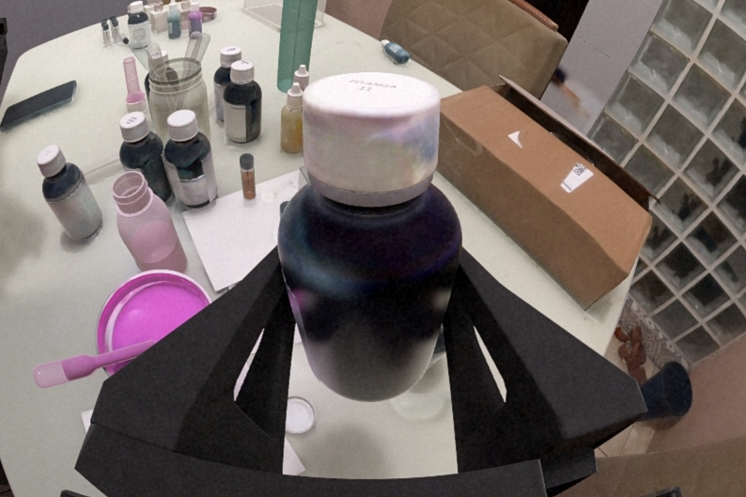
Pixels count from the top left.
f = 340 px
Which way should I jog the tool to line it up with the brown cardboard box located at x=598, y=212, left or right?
Right.
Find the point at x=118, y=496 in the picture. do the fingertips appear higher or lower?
Higher.
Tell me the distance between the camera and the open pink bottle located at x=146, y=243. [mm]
210 mm.
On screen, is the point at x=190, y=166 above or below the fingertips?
Above.
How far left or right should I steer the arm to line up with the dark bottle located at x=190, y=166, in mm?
Left 167 mm.
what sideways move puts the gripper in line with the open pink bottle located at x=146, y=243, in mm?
Left 168 mm.
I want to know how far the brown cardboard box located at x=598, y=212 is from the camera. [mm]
327 mm.
